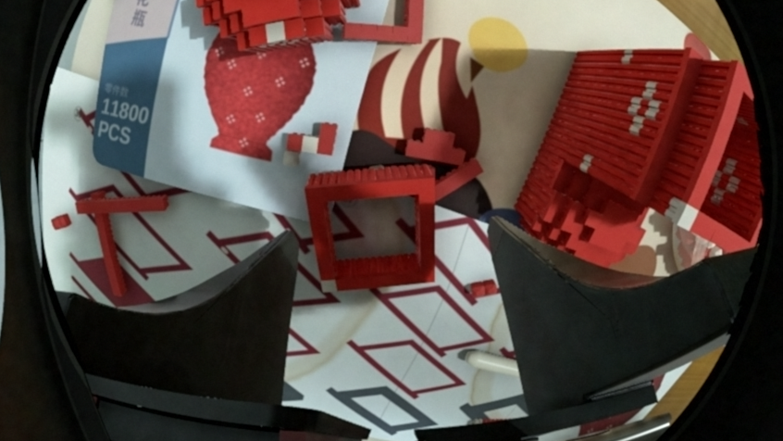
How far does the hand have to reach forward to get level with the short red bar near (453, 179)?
1.2 inches
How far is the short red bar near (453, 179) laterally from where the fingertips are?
right by 1.2 inches
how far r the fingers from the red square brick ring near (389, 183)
0.7 inches
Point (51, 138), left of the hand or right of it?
left
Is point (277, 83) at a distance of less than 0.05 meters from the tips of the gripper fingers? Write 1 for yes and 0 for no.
0
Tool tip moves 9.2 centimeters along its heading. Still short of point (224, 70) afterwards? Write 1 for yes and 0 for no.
0
